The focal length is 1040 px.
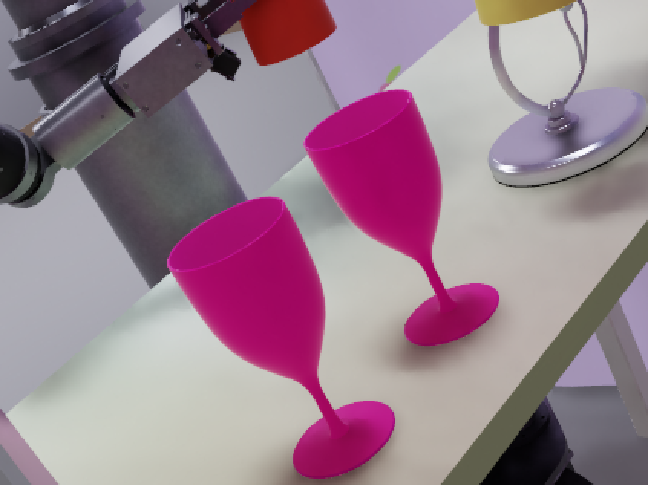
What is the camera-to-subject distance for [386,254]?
908 millimetres

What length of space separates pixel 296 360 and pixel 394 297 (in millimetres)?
213

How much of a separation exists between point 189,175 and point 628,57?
489 mm

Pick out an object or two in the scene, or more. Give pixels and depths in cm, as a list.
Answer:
- silver metal wine glass rack (540, 136): 93.0 cm
- pink wine glass (239, 266): 59.1 cm
- red wine glass (308, 22): 92.8 cm

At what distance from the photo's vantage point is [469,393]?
2.193 ft

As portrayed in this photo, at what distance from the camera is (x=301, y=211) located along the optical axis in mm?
1096

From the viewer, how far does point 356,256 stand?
935mm

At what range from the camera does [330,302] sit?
2.882 ft

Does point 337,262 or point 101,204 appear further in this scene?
point 101,204

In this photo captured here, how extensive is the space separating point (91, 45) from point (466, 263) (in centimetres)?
50.3

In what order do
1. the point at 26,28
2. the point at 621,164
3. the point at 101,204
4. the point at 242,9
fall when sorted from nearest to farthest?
the point at 621,164 → the point at 242,9 → the point at 26,28 → the point at 101,204

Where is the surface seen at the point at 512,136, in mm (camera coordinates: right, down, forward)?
(174, -98, 959)

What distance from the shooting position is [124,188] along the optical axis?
1.16m

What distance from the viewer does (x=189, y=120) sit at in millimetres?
1182

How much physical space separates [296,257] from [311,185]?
0.54 m

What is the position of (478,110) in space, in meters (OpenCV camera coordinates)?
(0.166, -0.141, 1.115)

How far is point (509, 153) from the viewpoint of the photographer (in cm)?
92.8

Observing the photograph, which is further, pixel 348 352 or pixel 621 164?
pixel 621 164
